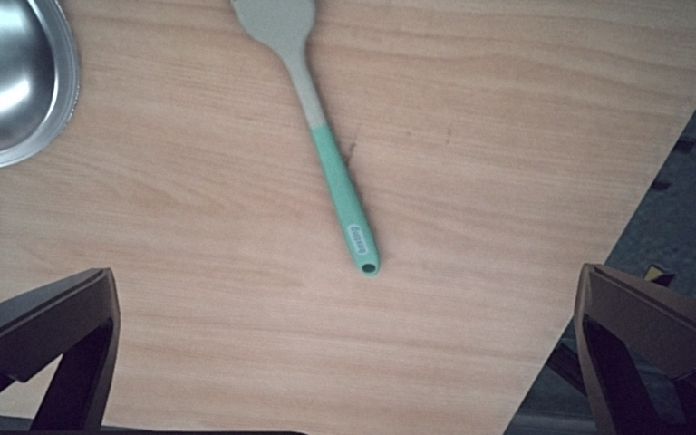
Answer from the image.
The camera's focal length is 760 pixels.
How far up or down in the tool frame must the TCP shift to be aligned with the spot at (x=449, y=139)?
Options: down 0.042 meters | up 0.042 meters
down 0.042 meters
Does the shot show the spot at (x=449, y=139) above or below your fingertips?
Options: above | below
above
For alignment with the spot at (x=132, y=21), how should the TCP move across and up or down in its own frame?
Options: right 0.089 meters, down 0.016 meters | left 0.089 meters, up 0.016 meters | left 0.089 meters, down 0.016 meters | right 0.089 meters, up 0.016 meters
left 0.089 meters, up 0.016 meters
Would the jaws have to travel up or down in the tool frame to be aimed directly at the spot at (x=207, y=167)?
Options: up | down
down
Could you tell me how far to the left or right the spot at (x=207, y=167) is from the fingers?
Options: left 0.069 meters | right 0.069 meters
left 0.069 meters
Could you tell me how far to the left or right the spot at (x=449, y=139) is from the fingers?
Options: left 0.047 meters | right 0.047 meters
right 0.047 meters
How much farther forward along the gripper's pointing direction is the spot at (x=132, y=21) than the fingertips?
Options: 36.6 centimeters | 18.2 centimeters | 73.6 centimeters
18.2 centimeters
